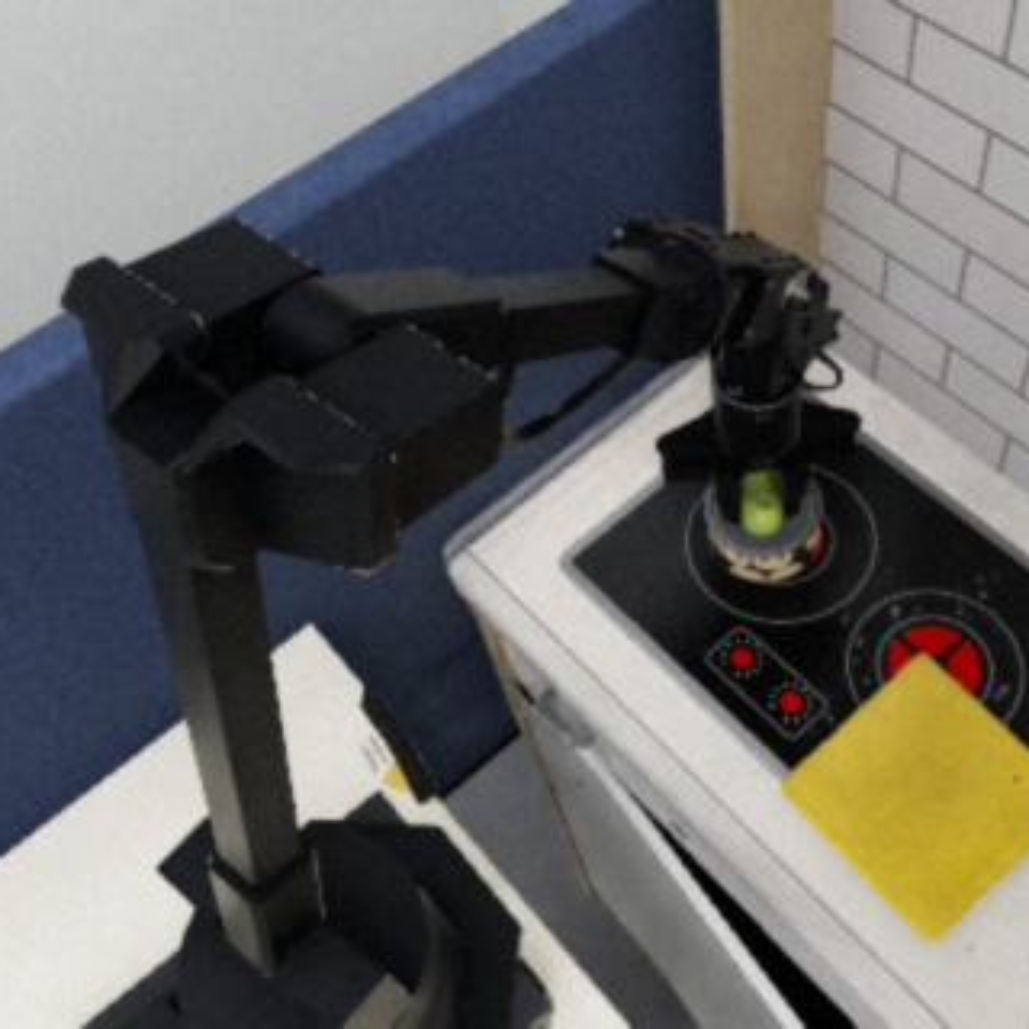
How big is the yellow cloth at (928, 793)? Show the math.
Real size ≈ 10.8 cm
Opposite edges: (852, 717), (1006, 871)
Size in pixels = sqrt((1006 - 852)^2 + (871 - 717)^2) = 218 px
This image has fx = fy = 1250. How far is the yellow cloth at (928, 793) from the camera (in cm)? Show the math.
Depth = focal length * real size / size in pixels = 1250 * 10.8 / 218 = 61.9 cm
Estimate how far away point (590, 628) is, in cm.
71.5
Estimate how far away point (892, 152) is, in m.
0.65
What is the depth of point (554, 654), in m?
0.71
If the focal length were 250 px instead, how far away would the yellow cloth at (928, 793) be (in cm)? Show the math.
Depth = focal length * real size / size in pixels = 250 * 10.8 / 218 = 12.4 cm
